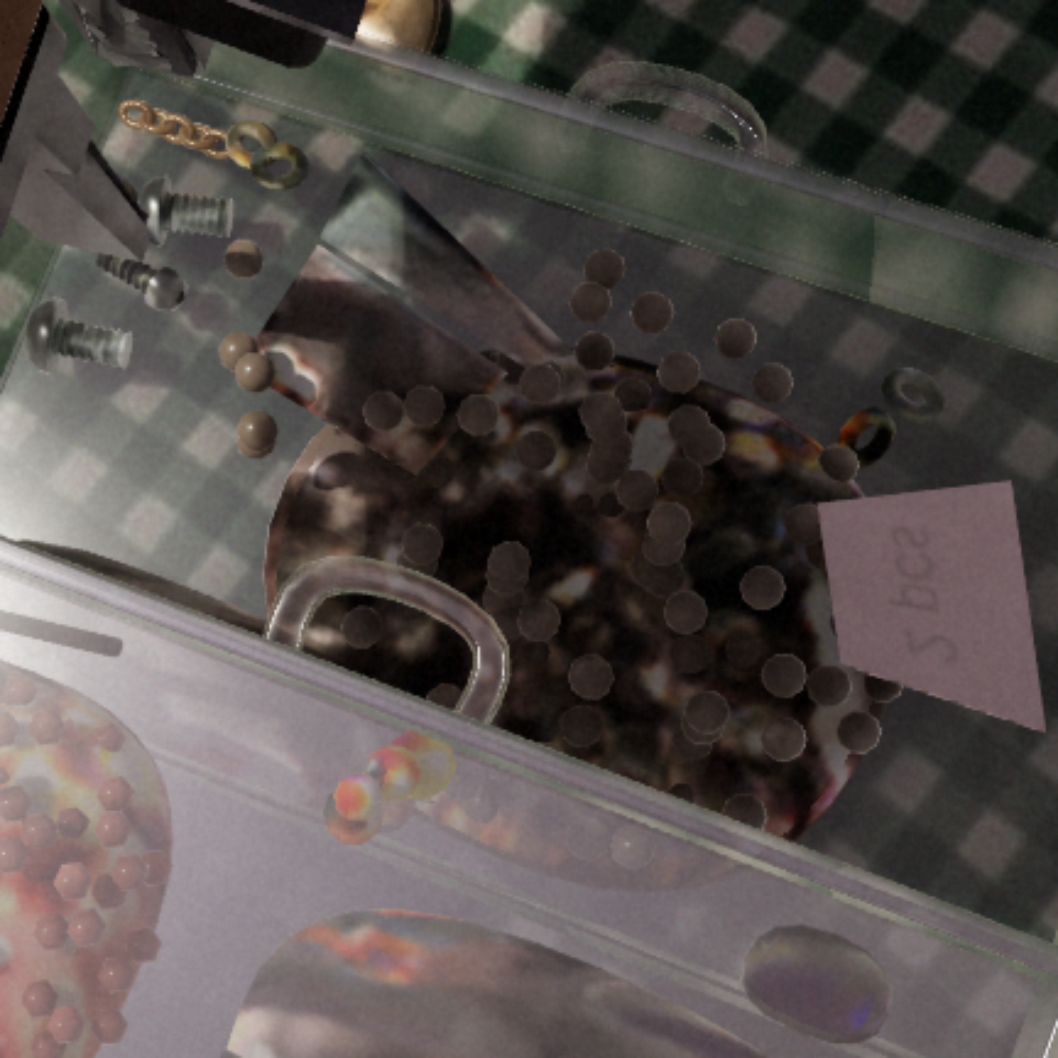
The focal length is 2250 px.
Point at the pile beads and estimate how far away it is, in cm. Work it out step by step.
Pixel: (667, 510)
Edge pixels: (225, 337), (973, 710)
Apparent size = √((973 − 225)² + (710 − 337)²) = 836 px
Physical size ≈ 11.6 cm
Depth = focal length × physical size / apparent size = 2250 × 11.6 / 836 = 31.2 cm
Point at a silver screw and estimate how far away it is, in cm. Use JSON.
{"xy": [111, 348], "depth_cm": 35.1}
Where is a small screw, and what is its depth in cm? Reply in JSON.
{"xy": [170, 292], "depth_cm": 35.1}
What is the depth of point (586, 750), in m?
0.32
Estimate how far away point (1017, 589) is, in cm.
30.3
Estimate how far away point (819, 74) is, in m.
0.35
